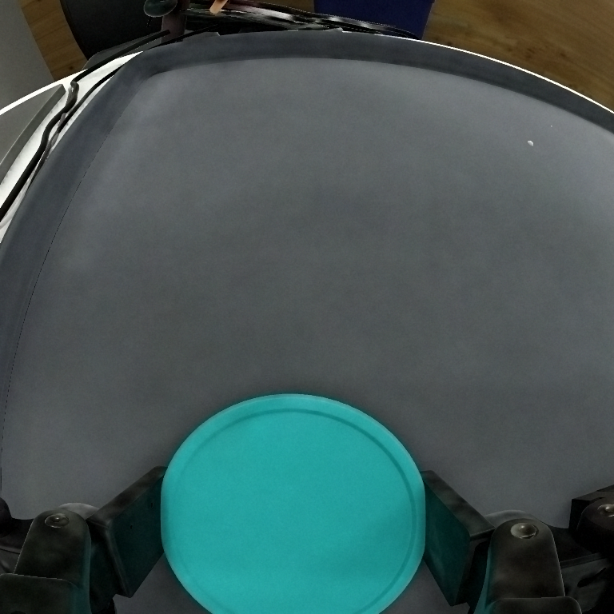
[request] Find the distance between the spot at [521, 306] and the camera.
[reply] About 11.1cm.
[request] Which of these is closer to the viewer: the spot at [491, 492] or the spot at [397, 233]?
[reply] It looks like the spot at [491, 492] is nearer.
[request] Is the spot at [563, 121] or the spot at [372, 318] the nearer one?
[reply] the spot at [372, 318]
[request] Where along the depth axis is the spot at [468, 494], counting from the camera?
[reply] I'd estimate 8.3cm.
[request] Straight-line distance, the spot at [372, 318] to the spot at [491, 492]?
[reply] Roughly 7.6cm.
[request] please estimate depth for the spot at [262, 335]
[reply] I'd say 10.6cm.
